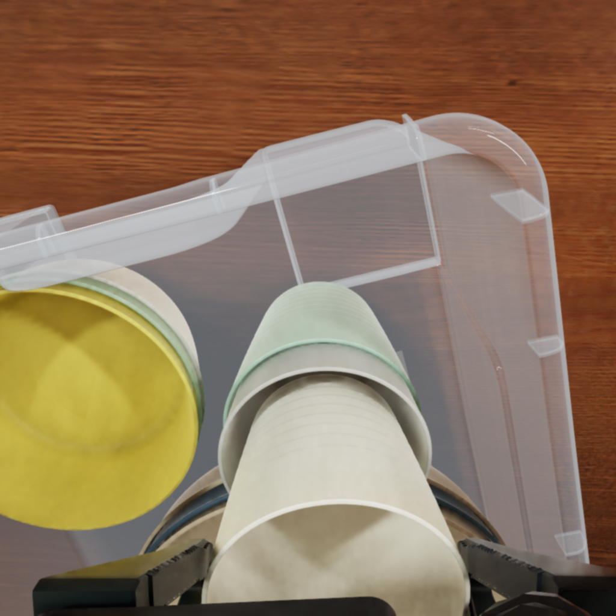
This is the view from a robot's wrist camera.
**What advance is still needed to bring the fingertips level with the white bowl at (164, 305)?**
99 mm

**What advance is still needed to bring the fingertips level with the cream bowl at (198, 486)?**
117 mm

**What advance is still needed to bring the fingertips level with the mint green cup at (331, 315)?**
72 mm

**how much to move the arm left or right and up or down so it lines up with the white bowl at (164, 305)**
Left 71 mm, up 63 mm

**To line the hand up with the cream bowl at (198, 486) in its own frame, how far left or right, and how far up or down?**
Left 61 mm, down 29 mm

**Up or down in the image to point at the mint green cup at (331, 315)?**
Up

